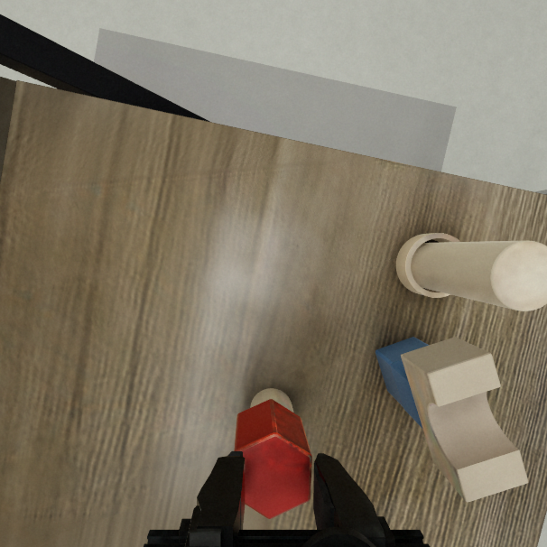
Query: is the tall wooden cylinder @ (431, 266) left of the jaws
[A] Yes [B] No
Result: [B] No
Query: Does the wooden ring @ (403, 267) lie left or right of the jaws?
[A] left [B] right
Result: [B] right
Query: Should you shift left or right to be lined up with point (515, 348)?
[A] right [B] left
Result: [A] right
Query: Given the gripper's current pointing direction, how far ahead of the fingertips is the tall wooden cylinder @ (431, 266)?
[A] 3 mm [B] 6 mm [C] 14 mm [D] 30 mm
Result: [D] 30 mm
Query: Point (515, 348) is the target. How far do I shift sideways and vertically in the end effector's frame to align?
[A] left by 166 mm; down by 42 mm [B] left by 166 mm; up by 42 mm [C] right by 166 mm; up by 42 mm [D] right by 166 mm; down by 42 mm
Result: [C] right by 166 mm; up by 42 mm
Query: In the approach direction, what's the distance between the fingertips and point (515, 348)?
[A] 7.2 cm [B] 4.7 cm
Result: [A] 7.2 cm
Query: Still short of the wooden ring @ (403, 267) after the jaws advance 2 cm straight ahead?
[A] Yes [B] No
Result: [A] Yes
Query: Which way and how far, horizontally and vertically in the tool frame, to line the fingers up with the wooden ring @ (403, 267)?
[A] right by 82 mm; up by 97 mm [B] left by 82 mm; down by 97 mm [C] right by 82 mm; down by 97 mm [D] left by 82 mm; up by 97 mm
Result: [A] right by 82 mm; up by 97 mm
